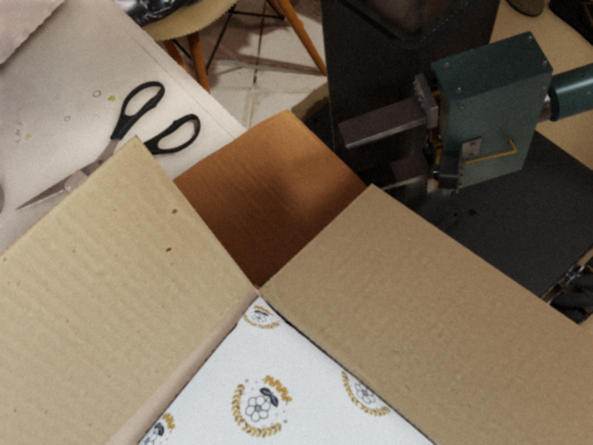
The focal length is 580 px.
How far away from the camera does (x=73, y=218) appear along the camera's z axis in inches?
11.12

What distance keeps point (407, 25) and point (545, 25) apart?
119.5 centimetres

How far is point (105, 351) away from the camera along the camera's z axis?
1.024ft

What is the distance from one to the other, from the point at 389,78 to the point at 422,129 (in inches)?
4.11

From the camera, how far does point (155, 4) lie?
1.063 m

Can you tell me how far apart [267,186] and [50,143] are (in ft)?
0.785

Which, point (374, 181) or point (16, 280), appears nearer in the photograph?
point (16, 280)

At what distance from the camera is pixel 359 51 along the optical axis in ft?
1.995

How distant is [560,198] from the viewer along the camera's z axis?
1.040 metres

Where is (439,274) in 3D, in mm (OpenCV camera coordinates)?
(91, 33, 372)

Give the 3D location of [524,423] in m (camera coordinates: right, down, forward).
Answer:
(0.125, 0.110, 0.320)

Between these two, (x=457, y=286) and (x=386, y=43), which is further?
(x=386, y=43)

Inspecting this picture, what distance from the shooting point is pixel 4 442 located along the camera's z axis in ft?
0.958

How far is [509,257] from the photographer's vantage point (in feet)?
3.291

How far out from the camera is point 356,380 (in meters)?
0.337

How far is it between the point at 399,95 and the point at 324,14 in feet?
0.386

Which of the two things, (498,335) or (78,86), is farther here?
(78,86)

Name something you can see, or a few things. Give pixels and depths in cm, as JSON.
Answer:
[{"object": "black handled scissors", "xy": [116, 137], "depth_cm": 58.2}]
